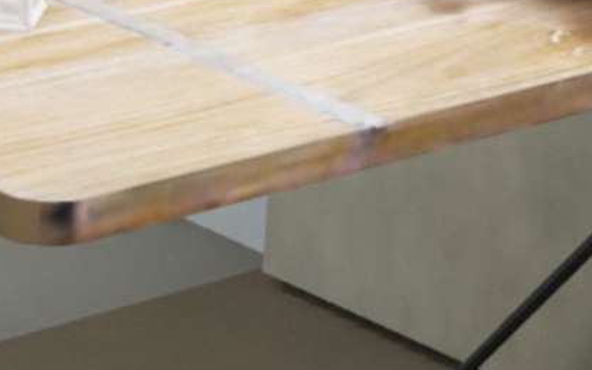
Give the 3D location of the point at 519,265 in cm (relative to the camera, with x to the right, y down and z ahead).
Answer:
(23.2, 8.4, 359.1)

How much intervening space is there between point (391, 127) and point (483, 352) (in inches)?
69.31

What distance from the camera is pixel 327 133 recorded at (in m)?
1.780

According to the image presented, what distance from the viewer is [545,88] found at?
187.9 centimetres

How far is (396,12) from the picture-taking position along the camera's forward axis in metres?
1.982

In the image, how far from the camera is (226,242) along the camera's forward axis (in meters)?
4.036

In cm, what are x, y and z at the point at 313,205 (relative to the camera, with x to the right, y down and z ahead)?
(1.9, 2.2, 382.0)

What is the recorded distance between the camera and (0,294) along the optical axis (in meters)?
3.853

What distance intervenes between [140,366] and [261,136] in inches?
75.84

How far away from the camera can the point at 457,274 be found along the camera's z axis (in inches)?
144.27

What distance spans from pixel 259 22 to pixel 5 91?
7.61 inches

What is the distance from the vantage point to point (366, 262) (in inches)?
148.45

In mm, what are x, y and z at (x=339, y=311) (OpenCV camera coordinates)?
(48, 141, 3850)

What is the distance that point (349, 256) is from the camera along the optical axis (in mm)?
3791

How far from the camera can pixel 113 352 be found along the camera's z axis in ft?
12.178
